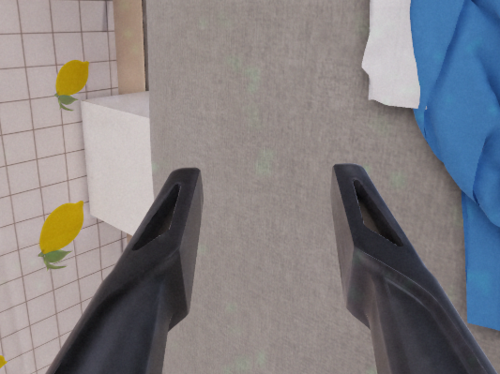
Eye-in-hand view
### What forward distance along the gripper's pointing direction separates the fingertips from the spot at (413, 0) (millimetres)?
137 mm

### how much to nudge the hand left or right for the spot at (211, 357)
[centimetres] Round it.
Left: 4 cm

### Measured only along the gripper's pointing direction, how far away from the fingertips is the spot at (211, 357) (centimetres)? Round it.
15 cm

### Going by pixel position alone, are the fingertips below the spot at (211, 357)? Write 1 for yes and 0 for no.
0

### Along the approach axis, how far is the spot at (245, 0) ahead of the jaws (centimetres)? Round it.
21 cm

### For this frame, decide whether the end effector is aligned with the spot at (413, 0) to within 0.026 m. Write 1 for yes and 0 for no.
0

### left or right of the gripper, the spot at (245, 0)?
Left

